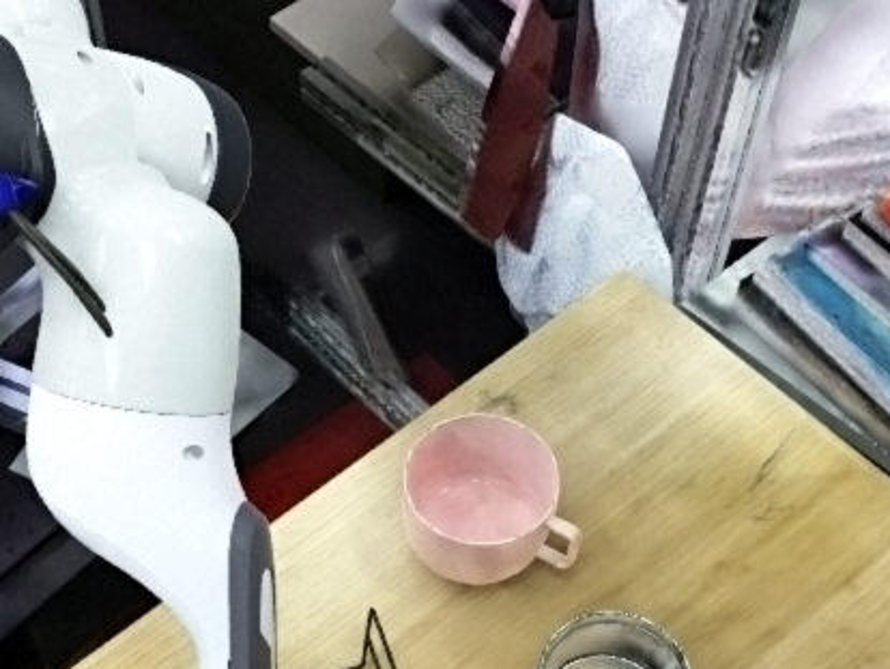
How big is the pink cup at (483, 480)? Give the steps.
Actual span ≈ 14.0 cm
Edge pixels: (471, 413), (502, 580)
Span in the image = √((502 - 471)² + (580 - 413)²) = 170 px
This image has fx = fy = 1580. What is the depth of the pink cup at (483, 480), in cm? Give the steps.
Distance from the camera = focal length · actual span / span in the image = 1580 · 14.0 / 170 = 130.1 cm
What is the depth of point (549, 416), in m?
1.414
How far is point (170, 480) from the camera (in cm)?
82.8
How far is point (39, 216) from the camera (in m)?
0.831
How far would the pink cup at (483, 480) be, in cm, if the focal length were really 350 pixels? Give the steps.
Distance from the camera = focal length · actual span / span in the image = 350 · 14.0 / 170 = 28.8 cm
